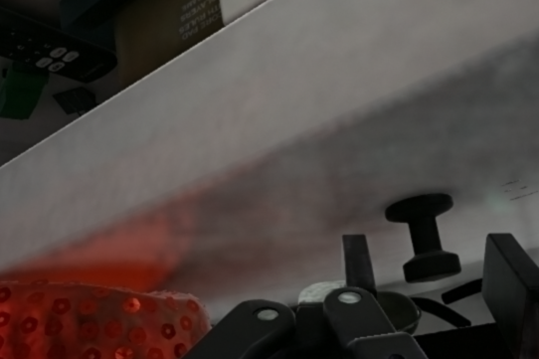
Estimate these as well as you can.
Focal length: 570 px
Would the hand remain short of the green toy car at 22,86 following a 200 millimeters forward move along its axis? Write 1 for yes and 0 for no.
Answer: 1
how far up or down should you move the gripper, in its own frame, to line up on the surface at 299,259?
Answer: down 23 millimeters
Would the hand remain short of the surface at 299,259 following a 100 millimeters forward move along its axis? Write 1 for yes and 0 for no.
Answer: 0
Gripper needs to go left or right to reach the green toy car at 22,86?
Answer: left
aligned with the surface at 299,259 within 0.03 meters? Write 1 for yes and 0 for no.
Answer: 0
